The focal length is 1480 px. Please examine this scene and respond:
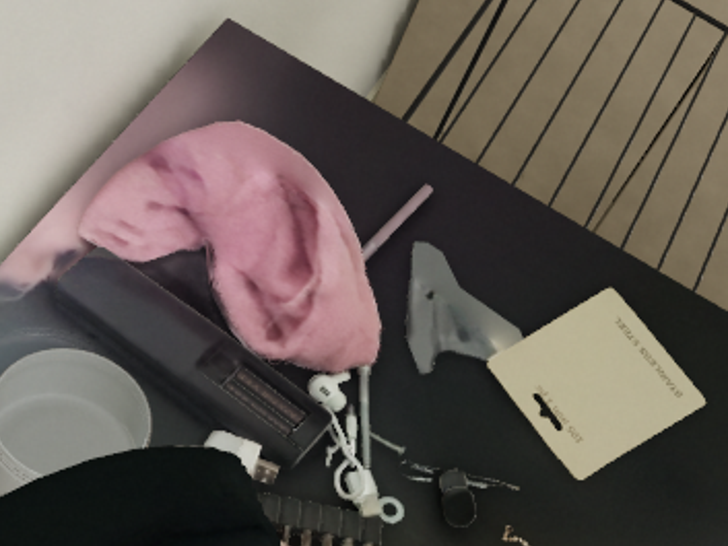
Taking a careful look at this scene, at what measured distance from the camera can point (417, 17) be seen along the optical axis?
1.916m

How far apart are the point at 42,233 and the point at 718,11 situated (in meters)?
1.100

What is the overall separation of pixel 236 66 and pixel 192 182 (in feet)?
0.487

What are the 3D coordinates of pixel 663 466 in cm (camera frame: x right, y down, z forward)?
(18.2, 11.7, 88.5)

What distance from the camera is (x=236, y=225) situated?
849 millimetres

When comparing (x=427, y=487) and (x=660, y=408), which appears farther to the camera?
(x=660, y=408)

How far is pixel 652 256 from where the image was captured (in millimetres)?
1999

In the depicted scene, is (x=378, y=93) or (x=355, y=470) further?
(x=378, y=93)

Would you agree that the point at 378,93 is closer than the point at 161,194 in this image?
No

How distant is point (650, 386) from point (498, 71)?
1.049 m

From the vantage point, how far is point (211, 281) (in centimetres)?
85.8

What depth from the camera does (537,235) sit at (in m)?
0.975

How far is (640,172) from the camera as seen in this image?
1.920m

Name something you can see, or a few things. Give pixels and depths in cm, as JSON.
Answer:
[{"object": "pink cloth", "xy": [310, 258], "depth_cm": 84.0}]

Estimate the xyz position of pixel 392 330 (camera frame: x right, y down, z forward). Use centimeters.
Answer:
(1.7, 3.5, 88.6)

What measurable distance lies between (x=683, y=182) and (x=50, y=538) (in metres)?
1.543

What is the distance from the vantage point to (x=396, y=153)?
0.981 m

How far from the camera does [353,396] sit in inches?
33.31
